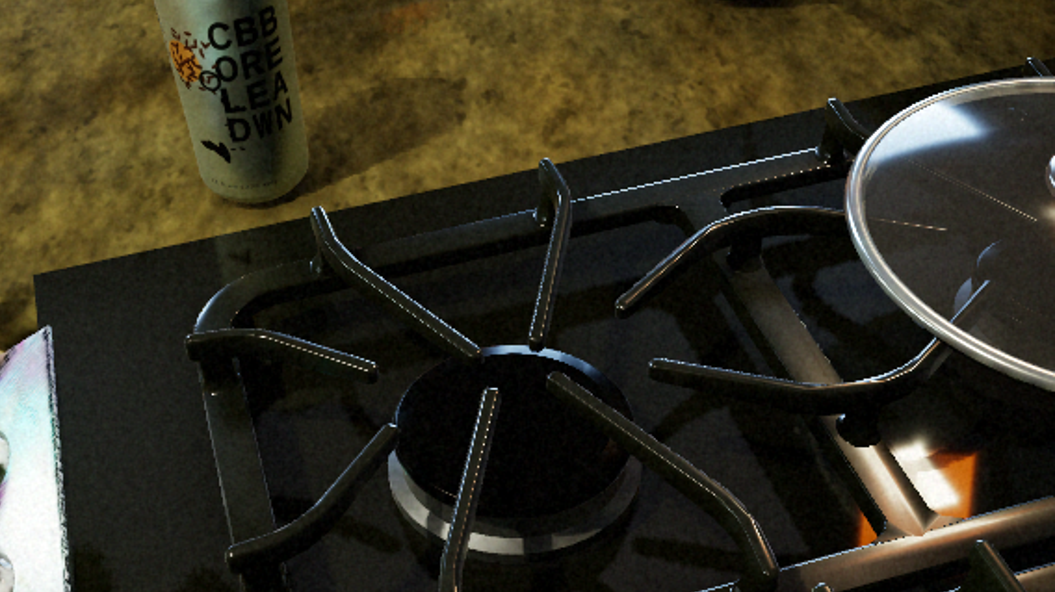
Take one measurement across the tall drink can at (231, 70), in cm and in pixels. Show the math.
Actual size: about 5.5 cm
Edges: (174, 80), (294, 60)
Size in pixels = sqrt((294 - 174)^2 + (80 - 60)^2) = 122 px
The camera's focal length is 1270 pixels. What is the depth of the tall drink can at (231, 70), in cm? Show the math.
Depth = focal length * actual size / size in pixels = 1270 * 5.5 / 122 = 57.3 cm
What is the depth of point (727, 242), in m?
0.51
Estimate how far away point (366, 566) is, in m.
0.47
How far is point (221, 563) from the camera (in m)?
0.47
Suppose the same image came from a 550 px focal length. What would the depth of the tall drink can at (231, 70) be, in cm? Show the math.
Depth = focal length * actual size / size in pixels = 550 * 5.5 / 122 = 24.8 cm
